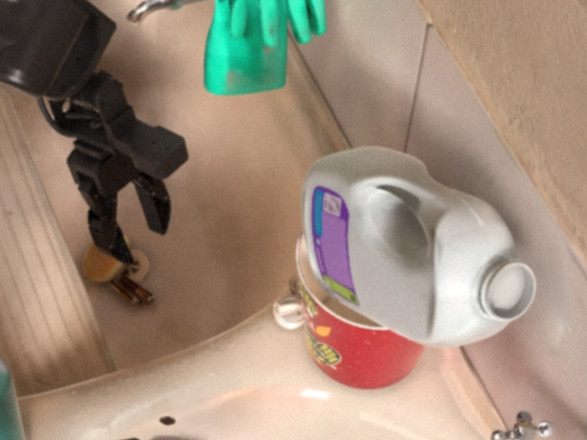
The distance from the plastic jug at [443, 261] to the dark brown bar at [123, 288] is 0.7 m.
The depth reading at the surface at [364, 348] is 1.4 m.
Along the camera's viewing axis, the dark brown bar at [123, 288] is 1.8 m out.
